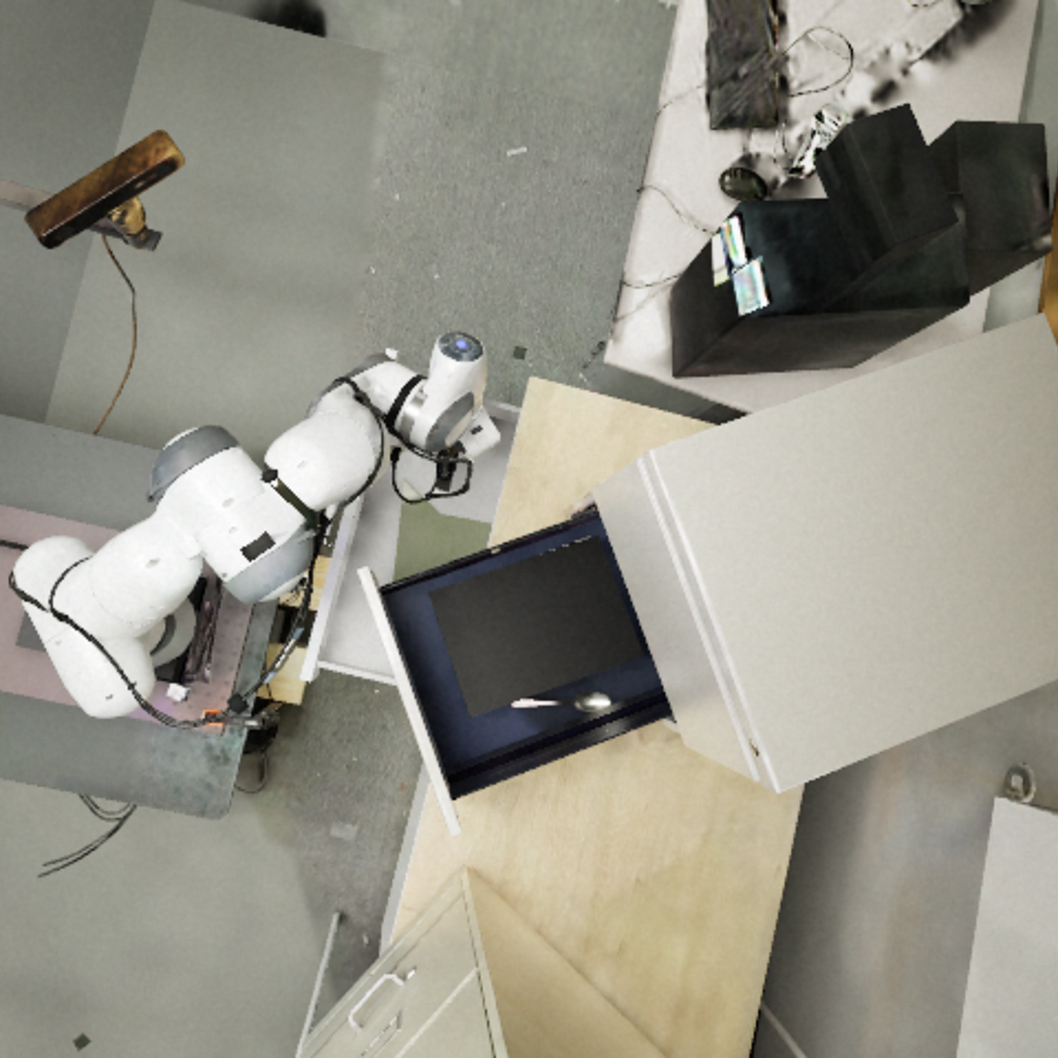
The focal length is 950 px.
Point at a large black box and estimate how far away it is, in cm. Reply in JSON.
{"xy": [728, 318], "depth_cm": 153.7}
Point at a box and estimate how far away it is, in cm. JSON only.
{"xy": [880, 166], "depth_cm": 138.2}
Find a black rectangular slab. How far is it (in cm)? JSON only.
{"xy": [558, 620], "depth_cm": 150.1}
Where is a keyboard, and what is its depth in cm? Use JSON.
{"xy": [748, 36], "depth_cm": 193.7}
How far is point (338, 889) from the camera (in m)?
2.422
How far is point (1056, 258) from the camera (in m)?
1.768
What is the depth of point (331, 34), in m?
2.615
